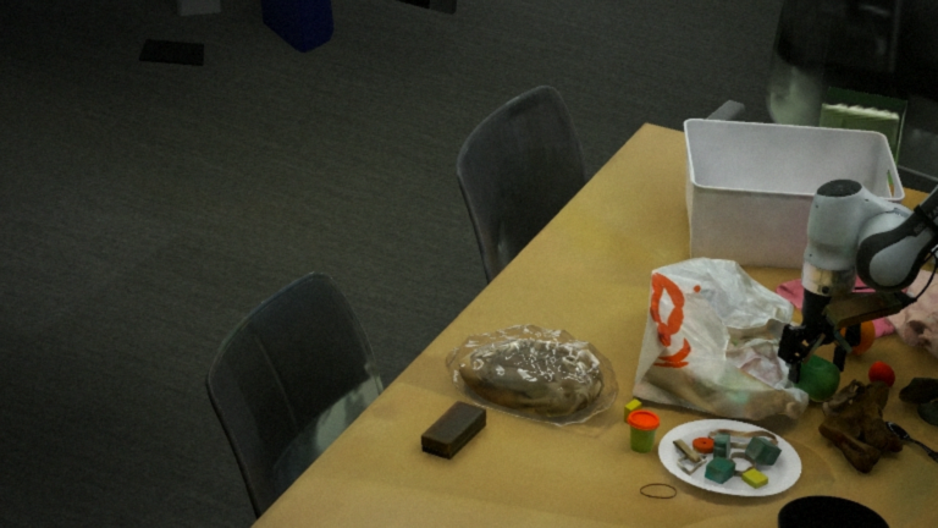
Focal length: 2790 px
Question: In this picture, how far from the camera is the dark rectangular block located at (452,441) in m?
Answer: Roughly 4.36 m

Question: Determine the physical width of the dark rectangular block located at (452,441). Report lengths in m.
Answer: Roughly 0.06 m

